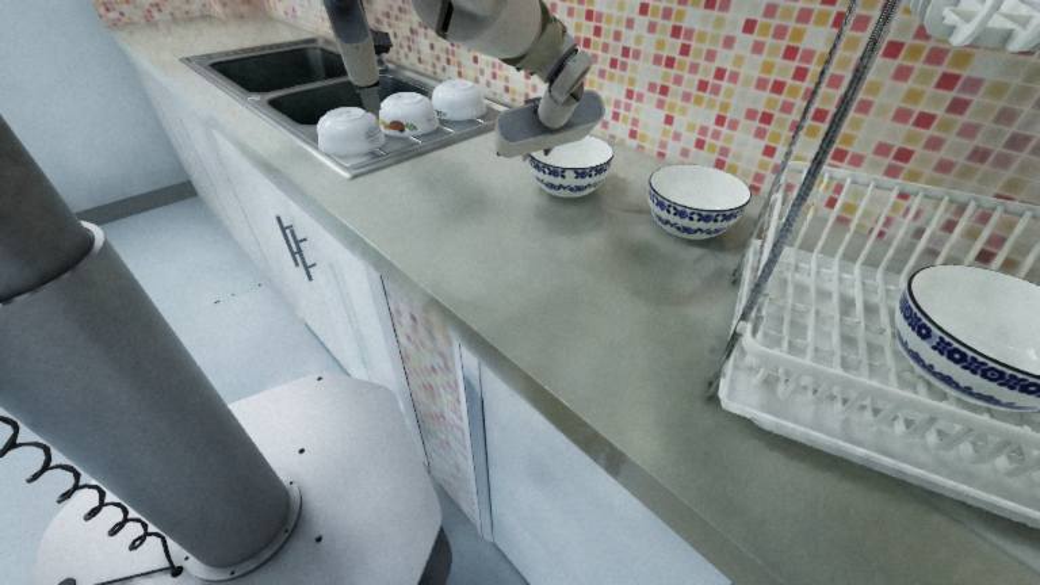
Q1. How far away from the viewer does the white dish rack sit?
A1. 21.3 cm

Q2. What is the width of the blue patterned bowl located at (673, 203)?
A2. 14.6 cm

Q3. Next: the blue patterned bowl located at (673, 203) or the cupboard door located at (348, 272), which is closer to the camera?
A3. The blue patterned bowl

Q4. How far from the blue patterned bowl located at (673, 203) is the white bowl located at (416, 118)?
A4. 63.9 cm

